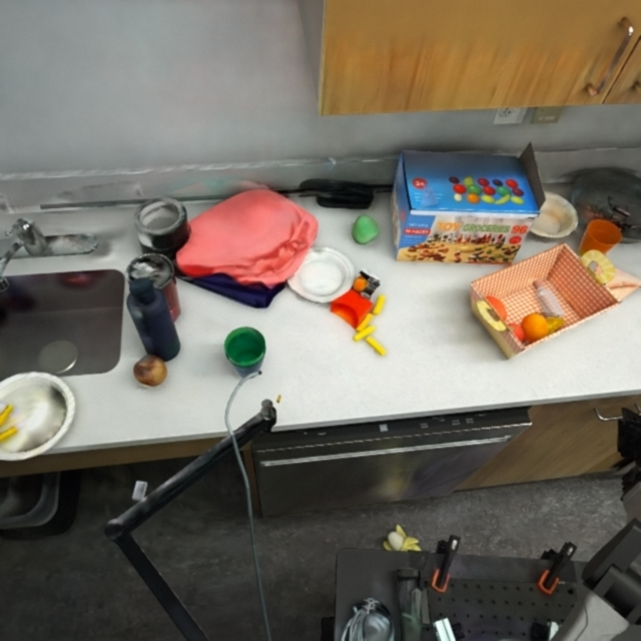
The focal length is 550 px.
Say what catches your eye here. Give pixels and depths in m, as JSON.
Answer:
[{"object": "white plate", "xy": [39, 396], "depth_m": 1.092}, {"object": "black cylinder", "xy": [153, 208], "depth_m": 1.255}, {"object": "blue toy box", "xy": [479, 214], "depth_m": 1.188}, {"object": "coral pink cloth", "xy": [222, 236], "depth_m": 1.265}]

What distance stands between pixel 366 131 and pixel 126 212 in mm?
611

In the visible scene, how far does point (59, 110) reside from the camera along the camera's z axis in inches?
45.25

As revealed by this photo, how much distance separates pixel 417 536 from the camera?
5.999 ft

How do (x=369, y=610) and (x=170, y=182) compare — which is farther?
(x=170, y=182)

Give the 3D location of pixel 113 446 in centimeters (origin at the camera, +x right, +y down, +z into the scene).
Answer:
(-39.9, 24.3, 107.0)

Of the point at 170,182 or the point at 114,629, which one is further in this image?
the point at 114,629

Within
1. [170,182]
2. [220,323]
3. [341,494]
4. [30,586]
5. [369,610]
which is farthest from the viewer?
[30,586]

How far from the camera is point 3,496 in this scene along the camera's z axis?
1.590 m

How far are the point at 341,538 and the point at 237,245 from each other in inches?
42.28

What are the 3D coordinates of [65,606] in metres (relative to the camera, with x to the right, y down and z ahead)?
(-0.767, 0.860, 1.668)

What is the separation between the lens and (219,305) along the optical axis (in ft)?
4.030

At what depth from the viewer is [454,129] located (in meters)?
1.327

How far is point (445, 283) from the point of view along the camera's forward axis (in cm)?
129.4

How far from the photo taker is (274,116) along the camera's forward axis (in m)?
1.230

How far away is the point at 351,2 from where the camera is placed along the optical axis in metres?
0.688

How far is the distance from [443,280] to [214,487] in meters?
1.088

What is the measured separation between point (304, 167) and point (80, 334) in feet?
2.220
